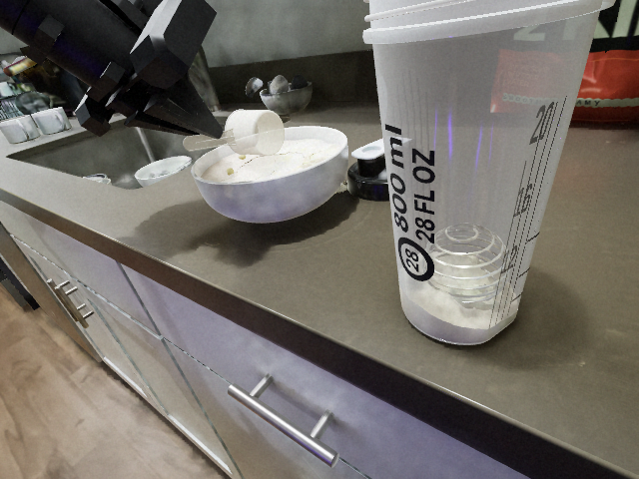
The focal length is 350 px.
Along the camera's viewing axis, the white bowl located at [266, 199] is 30.9 cm out.
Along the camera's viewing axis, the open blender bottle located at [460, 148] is 14.0 cm out.
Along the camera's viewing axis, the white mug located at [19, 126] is 105.4 cm out.
